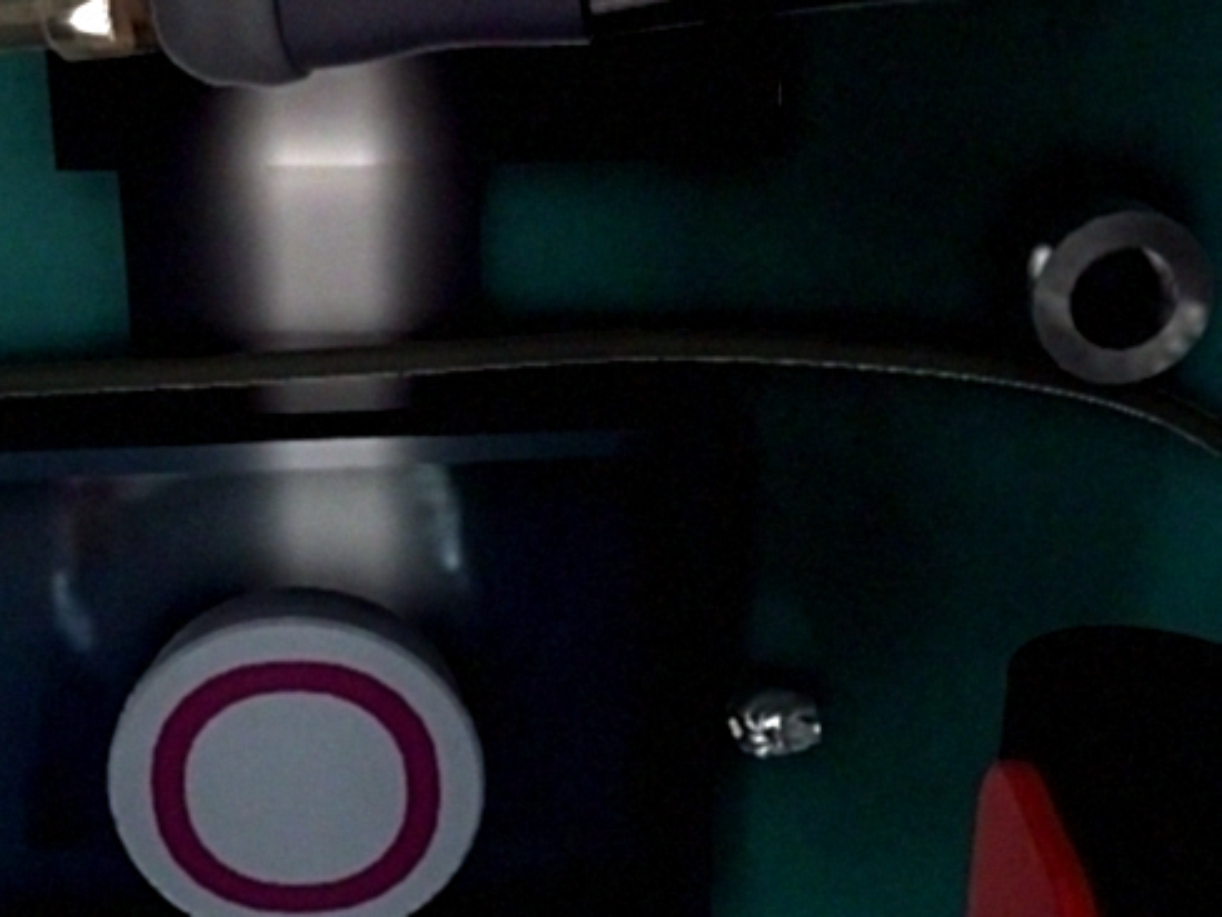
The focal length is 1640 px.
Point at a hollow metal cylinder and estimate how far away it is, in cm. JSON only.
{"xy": [1135, 276], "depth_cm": 27.9}
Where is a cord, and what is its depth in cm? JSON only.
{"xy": [431, 362], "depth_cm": 27.5}
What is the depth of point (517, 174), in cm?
27.7
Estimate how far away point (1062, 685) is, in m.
0.14
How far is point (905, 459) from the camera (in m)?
0.29
